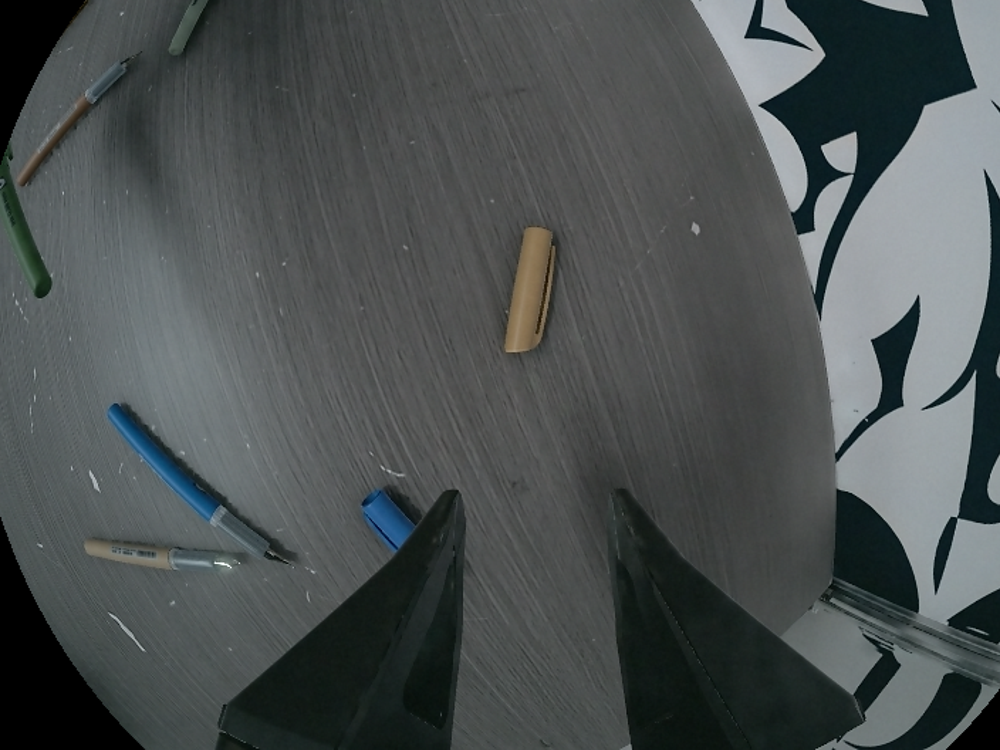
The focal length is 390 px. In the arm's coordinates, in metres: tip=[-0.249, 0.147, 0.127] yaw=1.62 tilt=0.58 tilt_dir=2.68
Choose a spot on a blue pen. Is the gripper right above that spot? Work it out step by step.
Blue pen: at (185, 485)
Where the gripper would land: (481, 437)
Error right in the image ≈ -0.150 m
Error up in the image ≈ -0.022 m
Image right, in the arm's axes = (cos(yaw), sin(yaw)) = (cos(1.62), sin(1.62)) = (-0.049, 0.999)
Image up, in the arm's axes = (-sin(yaw), cos(yaw)) = (-0.999, -0.049)
Move = error right × image right + error up × image up = -0.150 × (-0.049, 0.999) + (-0.022) × (-0.999, -0.049) = (0.029, -0.149) m
New position = tip + move = (-0.249, 0.147) + (0.029, -0.149) = (-0.220, -0.002) m
Distance to move = √(0.029² + (-0.149)²) = 0.152 m
Lined up (within 0.02 m)? 0.152 ≥ 0.02, so no
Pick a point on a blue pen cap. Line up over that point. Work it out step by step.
Blue pen cap: at (378, 519)
Where the gripper would land: (481, 437)
Error right in the image ≈ -0.051 m
Error up in the image ≈ -0.033 m
Image right, in the arm's axes = (cos(yaw), sin(yaw)) = (cos(1.62), sin(1.62)) = (-0.049, 0.999)
Image up, in the arm's axes = (-sin(yaw), cos(yaw)) = (-0.999, -0.049)
Move = error right × image right + error up × image up = -0.051 × (-0.049, 0.999) + (-0.033) × (-0.999, -0.049) = (0.035, -0.049) m
New position = tip + move = (-0.249, 0.147) + (0.035, -0.049) = (-0.214, 0.098) m
Distance to move = √(0.035² + (-0.049)²) = 0.060 m
Lined up before the move (within 0.02 m)? 0.060 ≥ 0.02, so no
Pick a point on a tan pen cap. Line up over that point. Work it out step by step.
Tan pen cap: at (526, 303)
Where the gripper would land: (481, 437)
Error right in the image ≈ 0.018 m
Error up in the image ≈ 0.061 m
Image right, in the arm's axes = (cos(yaw), sin(yaw)) = (cos(1.62), sin(1.62)) = (-0.049, 0.999)
Image up, in the arm's axes = (-sin(yaw), cos(yaw)) = (-0.999, -0.049)
Move = error right × image right + error up × image up = 0.018 × (-0.049, 0.999) + 0.061 × (-0.999, -0.049) = (-0.062, 0.015) m
New position = tip + move = (-0.249, 0.147) + (-0.062, 0.015) = (-0.311, 0.162) m
Distance to move = √((-0.062)² + 0.015²) = 0.064 m
Lined up before the move (within 0.02 m)? 0.064 ≥ 0.02, so no
